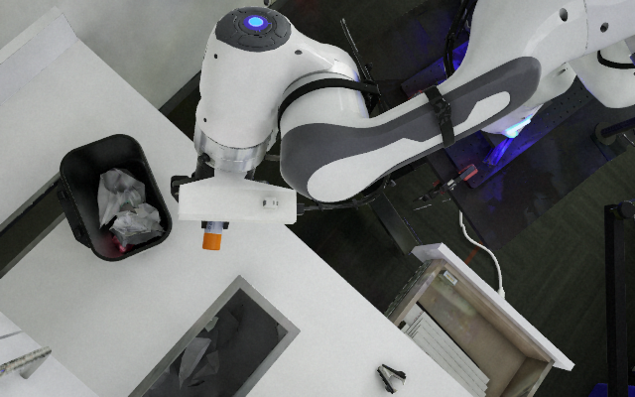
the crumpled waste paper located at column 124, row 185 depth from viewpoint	85.6 centimetres
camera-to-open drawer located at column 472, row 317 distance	119.5 centimetres
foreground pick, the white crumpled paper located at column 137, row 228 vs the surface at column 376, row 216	The white crumpled paper located at column 137, row 228
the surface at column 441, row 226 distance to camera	197.7 centimetres
